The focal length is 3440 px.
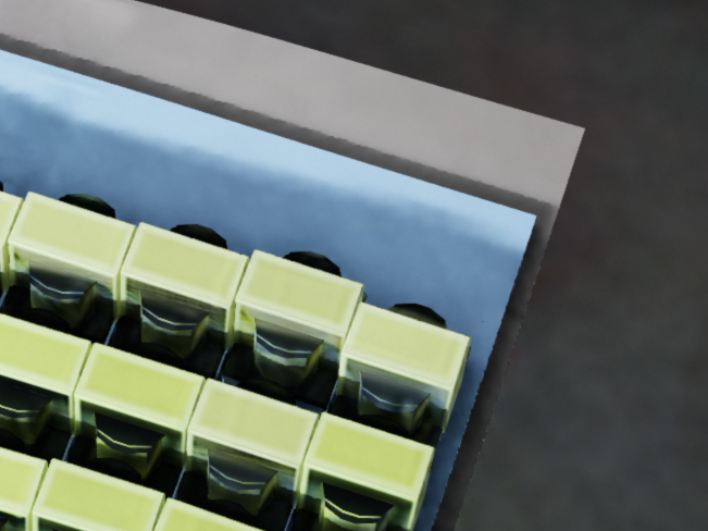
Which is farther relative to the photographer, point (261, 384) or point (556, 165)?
point (556, 165)

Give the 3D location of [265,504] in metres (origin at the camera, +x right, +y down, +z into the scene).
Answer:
(-0.015, 0.041, 0.584)

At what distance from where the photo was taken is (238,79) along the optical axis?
63.2cm

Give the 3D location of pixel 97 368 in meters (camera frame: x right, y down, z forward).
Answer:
(-0.043, 0.017, 0.577)

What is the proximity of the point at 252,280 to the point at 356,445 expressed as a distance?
35 mm

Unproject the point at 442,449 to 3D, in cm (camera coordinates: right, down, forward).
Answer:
(1.5, 3.2, 59.8)

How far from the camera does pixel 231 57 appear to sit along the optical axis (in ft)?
2.079

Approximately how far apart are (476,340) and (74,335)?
71 millimetres

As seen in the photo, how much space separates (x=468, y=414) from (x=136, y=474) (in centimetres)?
6.3

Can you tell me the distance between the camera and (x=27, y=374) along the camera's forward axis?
0.575 meters

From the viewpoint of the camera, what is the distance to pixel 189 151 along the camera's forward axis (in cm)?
62.0

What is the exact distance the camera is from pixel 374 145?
2.060 feet

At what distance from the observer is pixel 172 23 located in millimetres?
636

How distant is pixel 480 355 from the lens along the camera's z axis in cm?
60.6

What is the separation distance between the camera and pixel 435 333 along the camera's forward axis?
22.98 inches

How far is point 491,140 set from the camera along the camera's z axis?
2.067 feet

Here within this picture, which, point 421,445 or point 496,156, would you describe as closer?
point 421,445

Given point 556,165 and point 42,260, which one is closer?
point 42,260

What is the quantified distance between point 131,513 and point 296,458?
0.095 feet

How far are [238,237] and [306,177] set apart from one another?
0.017 m
